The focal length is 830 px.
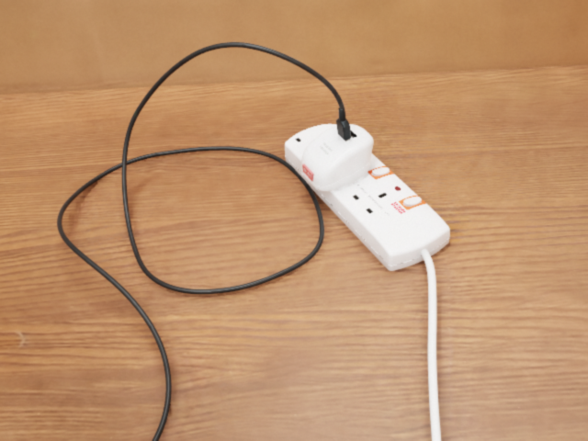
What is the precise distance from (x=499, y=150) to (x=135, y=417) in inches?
18.03

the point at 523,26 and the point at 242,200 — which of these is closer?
the point at 242,200

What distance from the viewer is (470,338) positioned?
26.60 inches

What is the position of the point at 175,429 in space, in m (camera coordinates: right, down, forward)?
(-0.090, 0.159, 0.628)

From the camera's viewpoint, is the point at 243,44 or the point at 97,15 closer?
the point at 243,44

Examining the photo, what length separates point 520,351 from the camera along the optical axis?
66.3 centimetres

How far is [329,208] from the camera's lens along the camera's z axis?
80.3 centimetres

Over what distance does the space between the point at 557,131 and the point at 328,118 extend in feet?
0.806

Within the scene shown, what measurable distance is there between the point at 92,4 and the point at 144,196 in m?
0.248

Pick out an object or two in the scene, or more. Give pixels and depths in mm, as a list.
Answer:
- black charging cable [84,258]: 714 mm
- white charger plug [322,159]: 773 mm
- white socket strip [379,191]: 777 mm

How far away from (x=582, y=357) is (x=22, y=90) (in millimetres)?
691

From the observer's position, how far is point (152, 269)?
0.755m

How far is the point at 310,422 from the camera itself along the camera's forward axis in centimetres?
62.6

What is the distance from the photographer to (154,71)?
3.172 ft

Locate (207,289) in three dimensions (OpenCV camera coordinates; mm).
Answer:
(-76, 61, 724)

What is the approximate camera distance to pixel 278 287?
730 mm

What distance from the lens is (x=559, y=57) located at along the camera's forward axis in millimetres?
958
